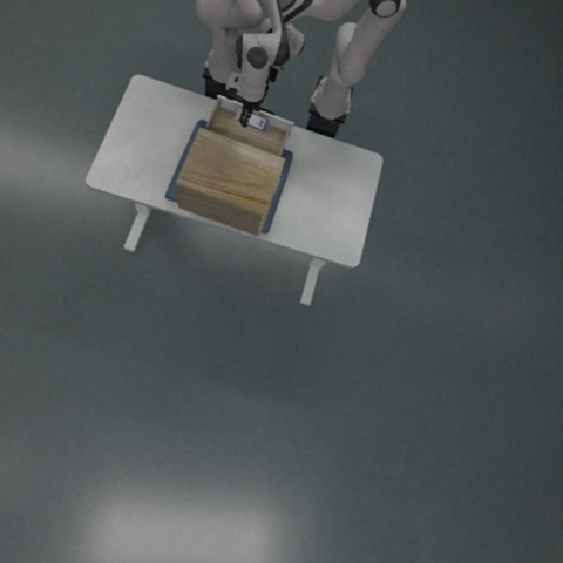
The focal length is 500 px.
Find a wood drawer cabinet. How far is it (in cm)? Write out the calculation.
Position in the image: (252, 162)
Edge pixels: (190, 147), (280, 179)
Span in the image = sqrt((280 - 190)^2 + (179 - 147)^2) = 96 px
Actual span: about 35.0 cm
Depth = focal length * actual span / span in the image = 500 * 35.0 / 96 = 182.3 cm
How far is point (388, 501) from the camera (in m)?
2.544
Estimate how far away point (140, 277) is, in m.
2.689
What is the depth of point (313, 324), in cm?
276.1
